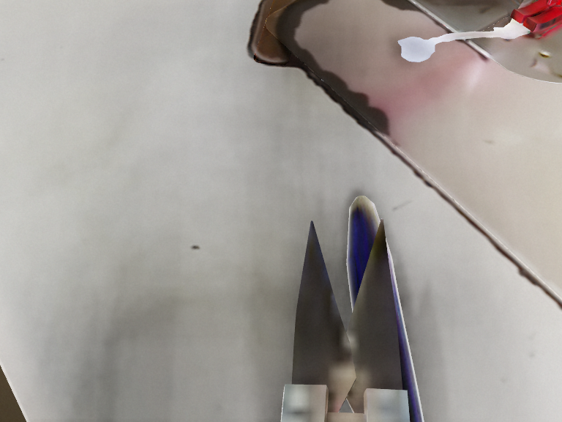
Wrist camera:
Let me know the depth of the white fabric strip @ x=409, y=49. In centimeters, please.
19 cm
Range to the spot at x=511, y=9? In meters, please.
0.22 m
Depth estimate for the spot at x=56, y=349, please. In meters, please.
0.16 m
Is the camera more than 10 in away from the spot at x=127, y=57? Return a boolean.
False
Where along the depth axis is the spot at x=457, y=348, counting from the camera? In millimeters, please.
147 mm
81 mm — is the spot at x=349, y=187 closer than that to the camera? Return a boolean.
False
